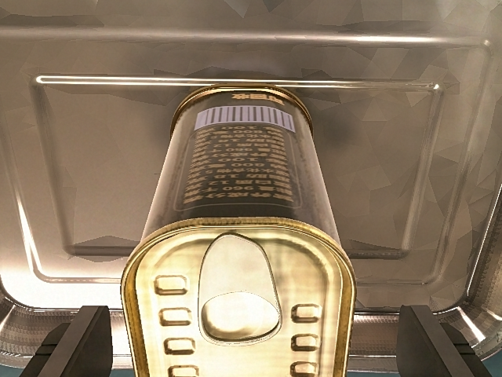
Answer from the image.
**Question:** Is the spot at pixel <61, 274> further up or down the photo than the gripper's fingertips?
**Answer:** Up

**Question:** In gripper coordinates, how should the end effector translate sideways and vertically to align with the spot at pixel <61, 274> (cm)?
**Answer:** Left by 8.5 centimetres, down by 1.7 centimetres

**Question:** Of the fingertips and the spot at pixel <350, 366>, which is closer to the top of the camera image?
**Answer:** The fingertips

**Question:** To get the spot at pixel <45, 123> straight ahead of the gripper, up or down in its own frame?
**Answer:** Up

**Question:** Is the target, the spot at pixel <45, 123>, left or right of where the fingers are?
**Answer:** Left

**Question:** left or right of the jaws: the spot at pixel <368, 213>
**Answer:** Right

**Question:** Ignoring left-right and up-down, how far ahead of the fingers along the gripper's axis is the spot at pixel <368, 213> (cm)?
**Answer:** 6.2 centimetres

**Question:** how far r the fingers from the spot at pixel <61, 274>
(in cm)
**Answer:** 11.0 centimetres

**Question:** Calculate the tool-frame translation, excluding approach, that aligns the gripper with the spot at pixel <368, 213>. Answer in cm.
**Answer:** Right by 4.8 centimetres, up by 1.3 centimetres

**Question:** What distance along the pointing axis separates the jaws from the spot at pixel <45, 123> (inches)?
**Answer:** 2.0 inches

